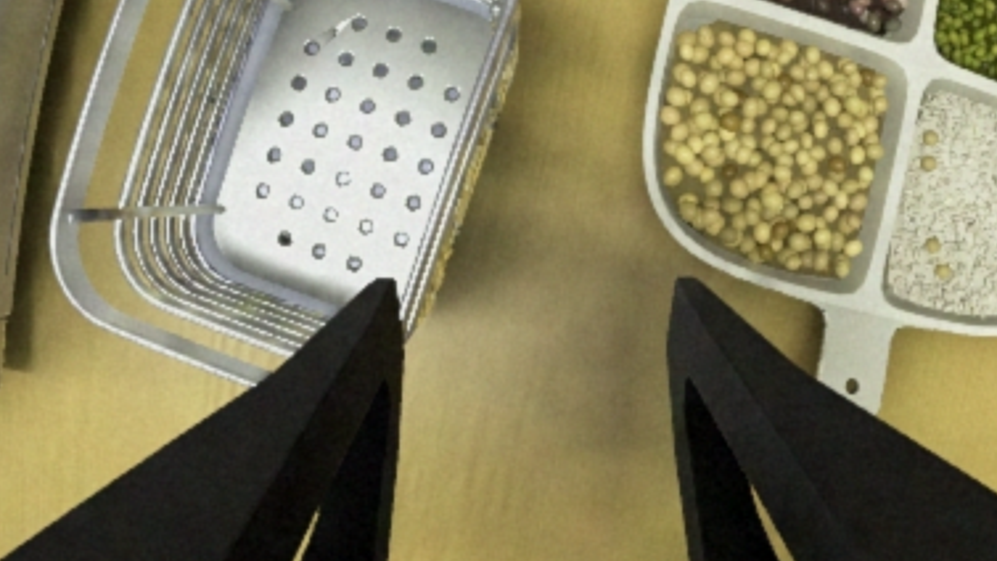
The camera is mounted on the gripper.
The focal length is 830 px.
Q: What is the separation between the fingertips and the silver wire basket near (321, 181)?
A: approximately 13.7cm
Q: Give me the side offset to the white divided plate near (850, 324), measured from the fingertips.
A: right by 9.2cm
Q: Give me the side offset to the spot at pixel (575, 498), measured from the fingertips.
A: right by 0.7cm
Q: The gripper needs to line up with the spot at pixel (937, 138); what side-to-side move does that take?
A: right by 12.5cm
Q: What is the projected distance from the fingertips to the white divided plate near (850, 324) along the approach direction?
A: approximately 8.4cm
